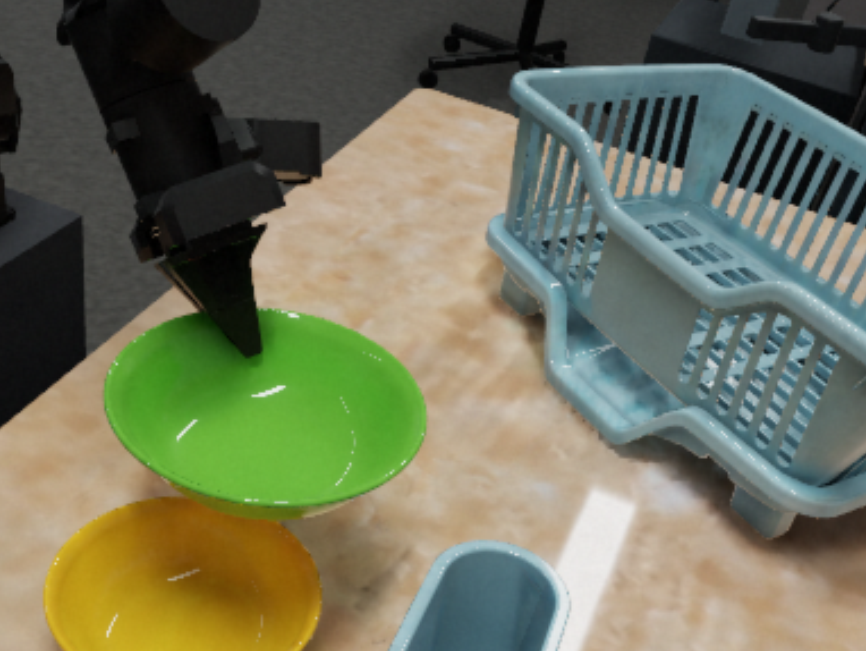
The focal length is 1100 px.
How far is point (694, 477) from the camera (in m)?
0.838
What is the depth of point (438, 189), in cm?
113.6
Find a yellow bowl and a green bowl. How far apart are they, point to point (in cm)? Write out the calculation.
Yellow bowl: at (155, 597), depth ≈ 63.6 cm
Green bowl: at (363, 407), depth ≈ 65.0 cm
Difference in the image plane ≈ 16.3 cm
Depth difference = 65.0 - 63.6 = 1.4 cm
Total distance = √(difference in the image plane² + depth difference²) = √(16.3² + 1.4²) = 16.4 cm
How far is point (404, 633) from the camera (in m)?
0.536
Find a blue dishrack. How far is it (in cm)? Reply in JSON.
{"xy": [703, 357], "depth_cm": 77.8}
